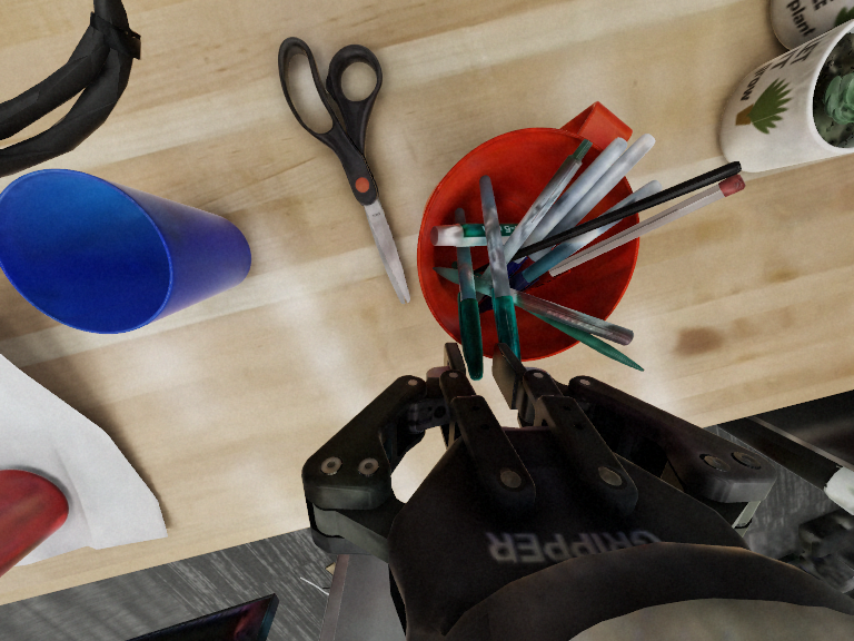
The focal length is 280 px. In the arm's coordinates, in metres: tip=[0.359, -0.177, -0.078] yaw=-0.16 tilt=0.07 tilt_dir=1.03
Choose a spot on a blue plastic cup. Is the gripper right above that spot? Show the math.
Blue plastic cup: pixel (95, 233)
Going straight down, the gripper lands at: (471, 353)
Error right in the picture ≈ -0.236 m
Error up in the picture ≈ 0.069 m
Picture right, in the arm's axes = (cos(yaw), sin(yaw)) = (cos(-0.16), sin(-0.16)) = (0.987, -0.159)
Picture up, in the arm's axes = (-sin(yaw), cos(yaw)) = (0.159, 0.987)
Move = error right × picture right + error up × picture up = -0.236 × (0.987, -0.159) + 0.069 × (0.159, 0.987) = (-0.222, 0.106) m
Target = tip + move = (0.359, -0.177) + (-0.222, 0.106) = (0.137, -0.071) m
Distance to move = √((-0.222)² + 0.106²) = 0.246 m
Lined up (within 0.02 m)? 0.246 ≥ 0.02, so no
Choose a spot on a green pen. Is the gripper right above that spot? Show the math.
Green pen: pixel (581, 334)
Going straight down, the gripper lands at: (471, 353)
Error right in the picture ≈ 0.071 m
Error up in the picture ≈ 0.011 m
Picture right, in the arm's axes = (cos(yaw), sin(yaw)) = (cos(-0.16), sin(-0.16)) = (0.987, -0.159)
Picture up, in the arm's axes = (-sin(yaw), cos(yaw)) = (0.159, 0.987)
Move = error right × picture right + error up × picture up = 0.071 × (0.987, -0.159) + 0.011 × (0.159, 0.987) = (0.072, 0.000) m
Target = tip + move = (0.359, -0.177) + (0.072, 0.000) = (0.431, -0.177) m
Distance to move = √(0.072² + 0.000²) = 0.072 m
Lined up (within 0.02 m)? 0.072 ≥ 0.02, so no
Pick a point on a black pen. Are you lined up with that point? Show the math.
Black pen: pixel (537, 247)
Going straight down, the gripper lands at: (471, 353)
Error right in the picture ≈ 0.047 m
Error up in the picture ≈ 0.065 m
Picture right, in the arm's axes = (cos(yaw), sin(yaw)) = (cos(-0.16), sin(-0.16)) = (0.987, -0.159)
Picture up, in the arm's axes = (-sin(yaw), cos(yaw)) = (0.159, 0.987)
Move = error right × picture right + error up × picture up = 0.047 × (0.987, -0.159) + 0.065 × (0.159, 0.987) = (0.057, 0.057) m
Target = tip + move = (0.359, -0.177) + (0.057, 0.057) = (0.416, -0.120) m
Distance to move = √(0.057² + 0.057²) = 0.081 m
Lined up (within 0.02 m)? 0.081 ≥ 0.02, so no
